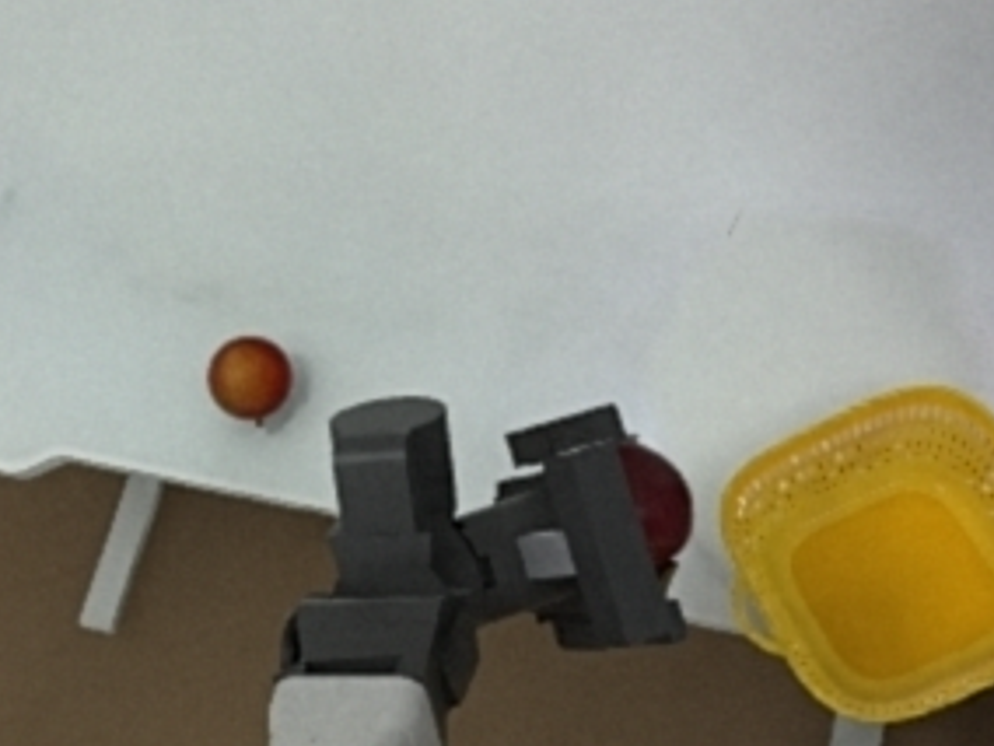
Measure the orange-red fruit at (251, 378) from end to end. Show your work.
True span: about 7.3 cm
Opposite edges: (210, 358), (290, 398)
Span in pixels = sqrt((290 - 210)^2 + (398 - 358)^2) = 89 px
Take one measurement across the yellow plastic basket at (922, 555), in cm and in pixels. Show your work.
True span: about 19.9 cm
Opposite edges: (841, 410), (972, 693)
Span in pixels = sqrt((972 - 841)^2 + (693 - 410)^2) = 312 px
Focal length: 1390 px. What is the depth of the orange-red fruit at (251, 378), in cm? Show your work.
Distance from the camera = focal length * true span / span in pixels = 1390 * 7.3 / 89 = 114.0 cm
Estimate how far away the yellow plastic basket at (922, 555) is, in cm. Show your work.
Distance from the camera = focal length * true span / span in pixels = 1390 * 19.9 / 312 = 88.7 cm
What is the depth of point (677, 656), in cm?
175.5
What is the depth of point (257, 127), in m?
1.303
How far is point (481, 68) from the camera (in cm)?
125.2
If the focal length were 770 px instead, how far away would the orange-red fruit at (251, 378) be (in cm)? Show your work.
Distance from the camera = focal length * true span / span in pixels = 770 * 7.3 / 89 = 63.2 cm
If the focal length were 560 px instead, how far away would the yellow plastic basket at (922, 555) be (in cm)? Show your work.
Distance from the camera = focal length * true span / span in pixels = 560 * 19.9 / 312 = 35.7 cm
